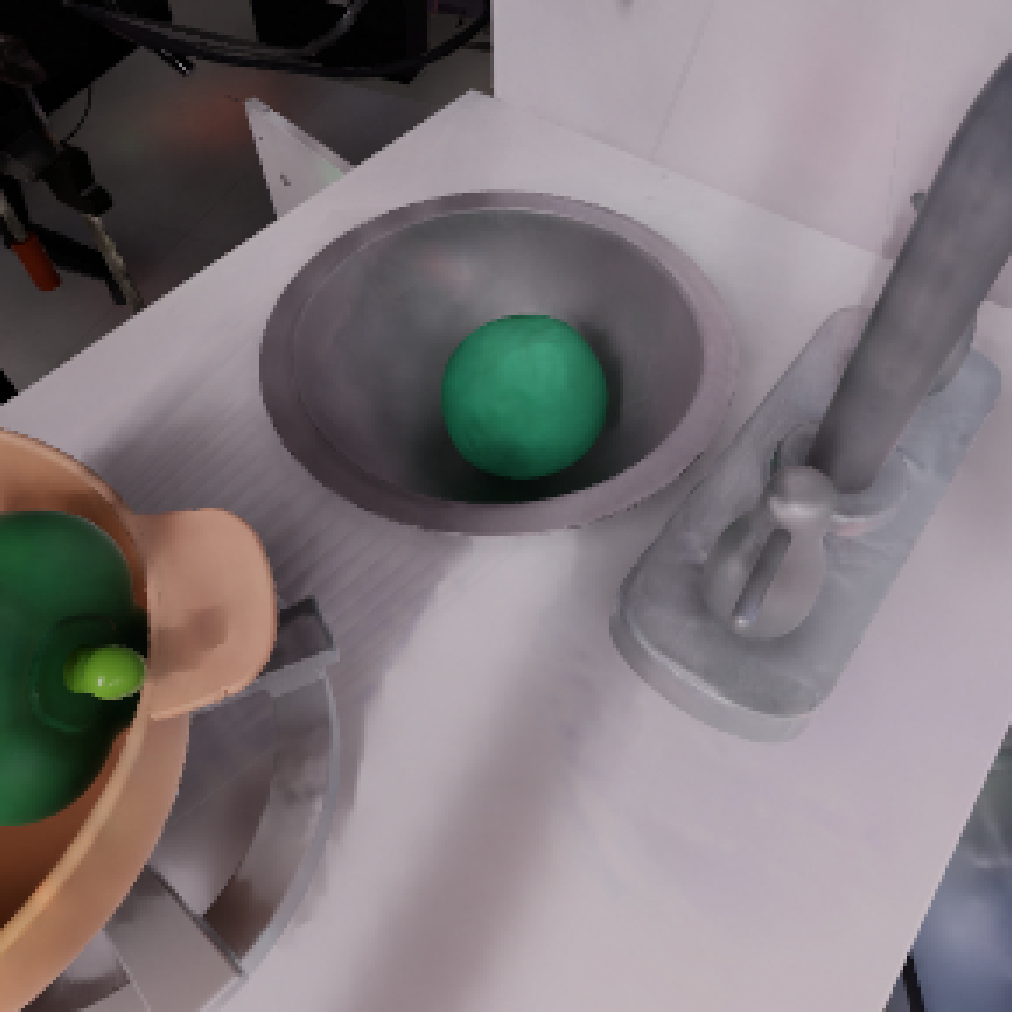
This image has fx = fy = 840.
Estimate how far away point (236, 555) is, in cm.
15.0
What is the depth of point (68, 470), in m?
0.160
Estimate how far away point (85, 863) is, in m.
0.120
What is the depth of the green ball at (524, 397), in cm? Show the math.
Actual size ≈ 6.1 cm
Edge pixels: (441, 397), (608, 397)
Size in pixels = 608 - 441 = 167 px
Depth = focal length × actual size / size in pixels = 840 × 6.1 / 167 = 30.7 cm
